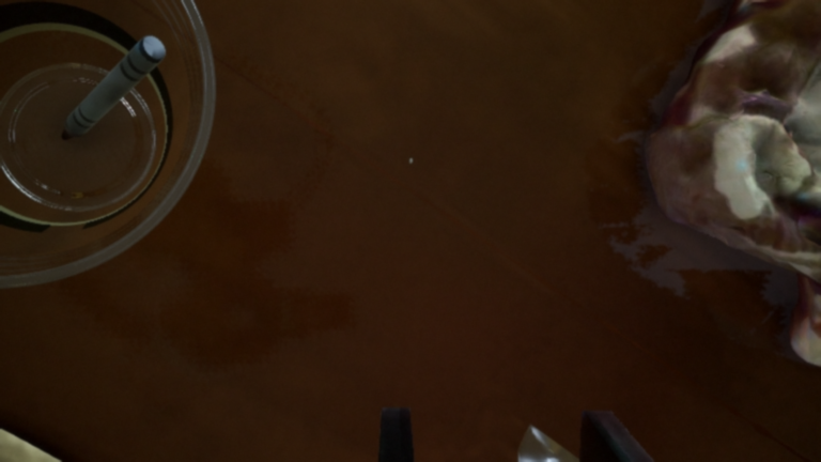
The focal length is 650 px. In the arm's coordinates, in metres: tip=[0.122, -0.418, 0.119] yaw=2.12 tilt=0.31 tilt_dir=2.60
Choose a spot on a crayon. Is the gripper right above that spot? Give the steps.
Crayon: pixel (106, 92)
Spot straight below the gripper: (365, 349)
Offset right in the picture: about -0.099 m
Offset up in the picture: about 0.097 m
Picture right, in the arm's axes = (cos(yaw), sin(yaw)) = (cos(2.12), sin(2.12)) = (-0.522, 0.853)
Picture up, in the arm's axes = (-sin(yaw), cos(yaw)) = (-0.853, -0.522)
Move = offset right * picture right + offset up * picture up = -0.099 * (-0.522, 0.853) + 0.097 * (-0.853, -0.522) = (-0.031, -0.135) m
New position = tip + move = (0.122, -0.418) + (-0.031, -0.135) = (0.091, -0.553) m
Distance to move = sqrt((-0.031)^2 + (-0.135)^2) = 0.139 m
Lined up (within 0.02 m)? 0.139 >= 0.02, so no
